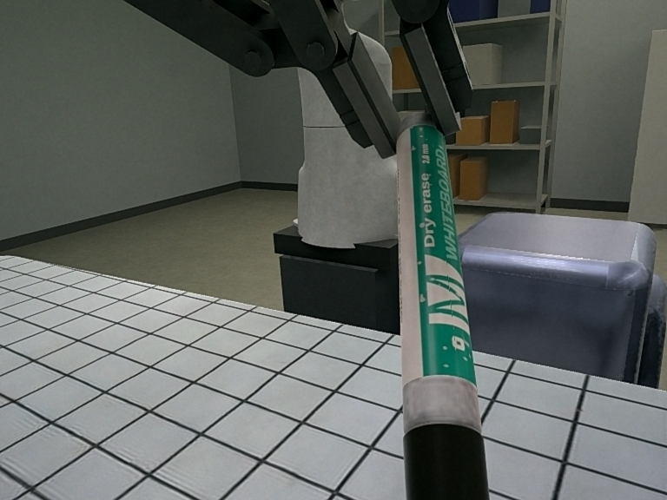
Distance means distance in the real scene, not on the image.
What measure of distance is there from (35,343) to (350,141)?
373 mm

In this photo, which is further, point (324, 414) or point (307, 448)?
point (324, 414)

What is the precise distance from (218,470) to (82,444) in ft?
0.300

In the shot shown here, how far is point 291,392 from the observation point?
33.8 centimetres

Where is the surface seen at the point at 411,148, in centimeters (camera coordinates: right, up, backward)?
(2.4, 3.1, -15.1)

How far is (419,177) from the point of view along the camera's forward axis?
141mm

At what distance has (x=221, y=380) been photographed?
357 millimetres

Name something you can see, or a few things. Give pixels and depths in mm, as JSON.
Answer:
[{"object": "marker", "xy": [440, 302], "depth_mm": 112}]

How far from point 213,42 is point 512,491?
243 millimetres

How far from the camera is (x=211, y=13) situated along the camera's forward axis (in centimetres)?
13.9

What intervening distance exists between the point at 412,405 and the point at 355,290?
0.490 m

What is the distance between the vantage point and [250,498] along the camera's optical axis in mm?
251

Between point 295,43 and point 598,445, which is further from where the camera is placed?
point 598,445

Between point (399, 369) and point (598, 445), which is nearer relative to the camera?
point (598, 445)

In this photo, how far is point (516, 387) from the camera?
332 mm

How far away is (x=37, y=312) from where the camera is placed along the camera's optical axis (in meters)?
0.497

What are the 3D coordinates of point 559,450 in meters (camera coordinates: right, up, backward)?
(0.125, -0.111, -0.272)

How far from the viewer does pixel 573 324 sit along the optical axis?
1.589ft
